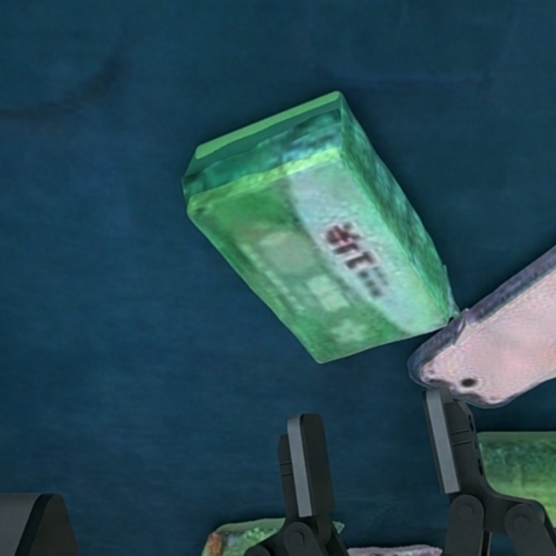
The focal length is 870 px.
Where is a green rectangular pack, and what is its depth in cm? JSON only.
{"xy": [257, 208], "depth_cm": 32.6}
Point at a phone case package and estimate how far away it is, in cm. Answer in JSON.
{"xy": [499, 337], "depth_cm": 42.9}
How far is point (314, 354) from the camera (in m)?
0.398
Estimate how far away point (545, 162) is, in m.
0.364
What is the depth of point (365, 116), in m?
0.344
